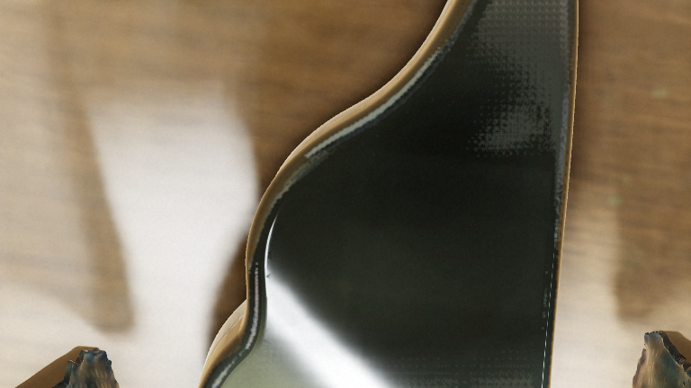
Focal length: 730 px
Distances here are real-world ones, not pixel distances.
Q1. Distance of the spot at pixel (416, 23) relative to the spot at pixel (115, 374)? Roughly is fine.
A1. Approximately 0.07 m

Q2. How much distance separates the camera from the spot at pixel (585, 258)? Roughly is fine.
A2. Approximately 0.10 m

Q3. Guess how far the spot at pixel (307, 358) is from the lens. Roughly is fine.
A3. Approximately 0.09 m

Q4. Which object has the greater depth, the spot at pixel (76, 382) or the spot at pixel (115, 374)?
A4. The spot at pixel (115, 374)

